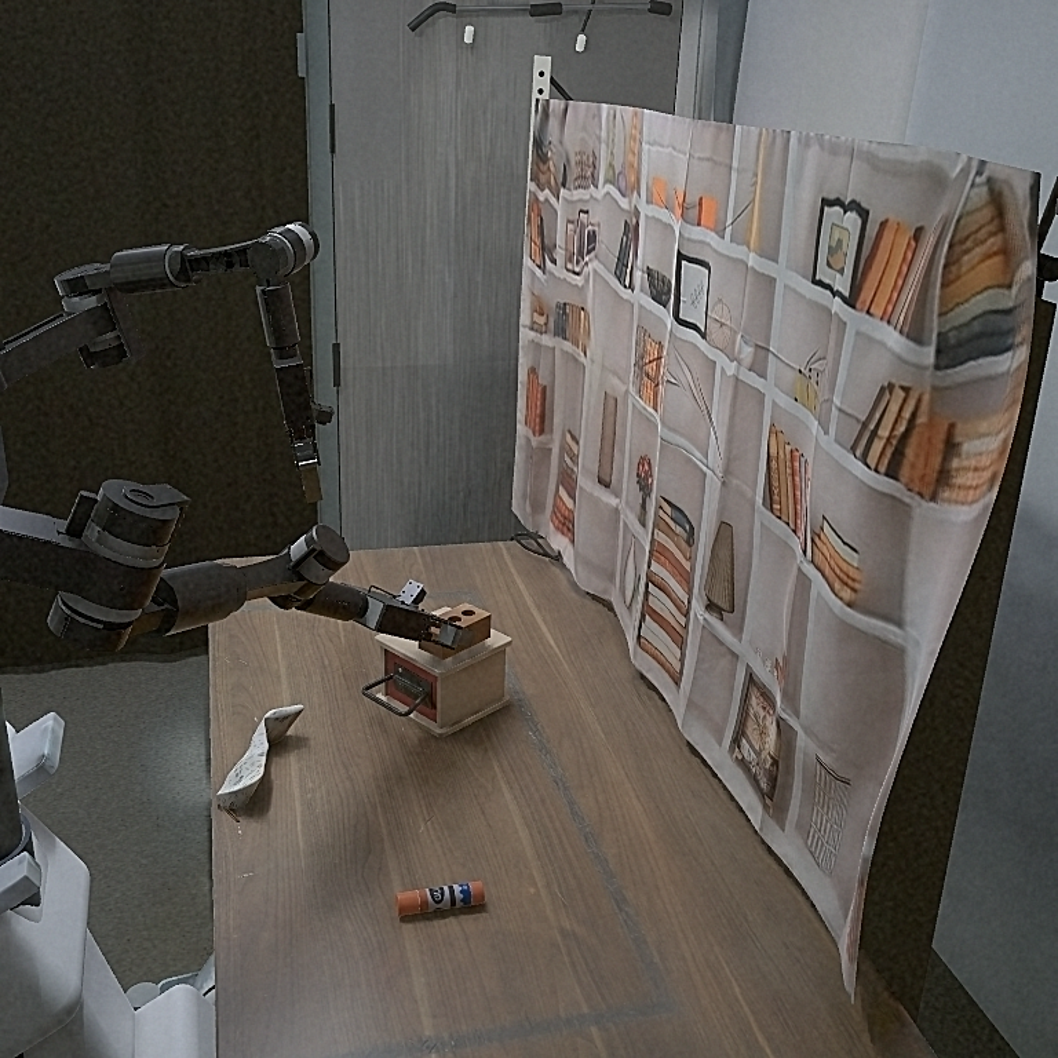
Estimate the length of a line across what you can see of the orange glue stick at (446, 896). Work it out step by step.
Real size ≈ 7.8 cm
Opposite edges: (418, 901), (483, 891)
Size in the image = √((483 - 418)² + (901 - 891)²) = 66 px
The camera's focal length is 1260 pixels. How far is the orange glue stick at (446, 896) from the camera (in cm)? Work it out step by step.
Depth = focal length × real size / size in the image = 1260 × 7.8 / 66 = 148.9 cm
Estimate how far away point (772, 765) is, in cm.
157.7
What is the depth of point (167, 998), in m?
1.918
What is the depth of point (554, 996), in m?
1.381
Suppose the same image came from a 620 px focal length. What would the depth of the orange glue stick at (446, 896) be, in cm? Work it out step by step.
Depth = focal length × real size / size in the image = 620 × 7.8 / 66 = 73.3 cm
